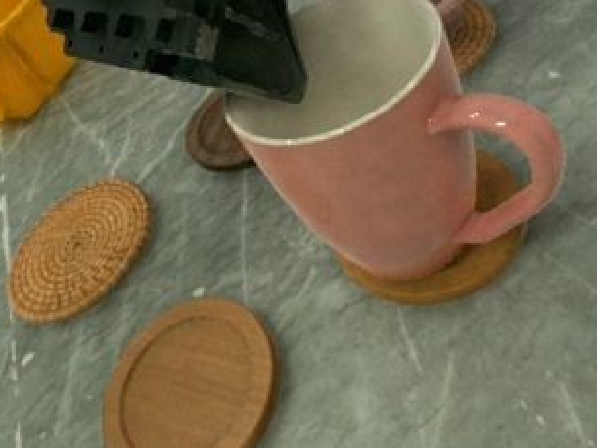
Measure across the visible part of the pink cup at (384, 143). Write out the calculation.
Physical size ≈ 7.9 cm
Edges: (305, 224), (455, 72)
Size in the image = √((455 − 305)² + (224 − 72)²) = 214 px
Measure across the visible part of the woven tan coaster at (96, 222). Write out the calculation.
Physical size ≈ 10.8 cm
Edges: (16, 312), (141, 188)
Size in the image = √((141 − 16)² + (312 − 188)²) = 176 px
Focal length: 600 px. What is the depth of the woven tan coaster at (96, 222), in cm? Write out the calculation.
Distance = focal length × physical size ÷ size in the image = 600 × 10.8 ÷ 176 = 36.8 cm
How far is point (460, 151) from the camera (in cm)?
21.3
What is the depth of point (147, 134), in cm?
45.3
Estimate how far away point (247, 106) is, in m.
0.239
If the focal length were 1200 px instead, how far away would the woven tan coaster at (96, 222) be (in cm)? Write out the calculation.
Distance = focal length × physical size ÷ size in the image = 1200 × 10.8 ÷ 176 = 73.6 cm
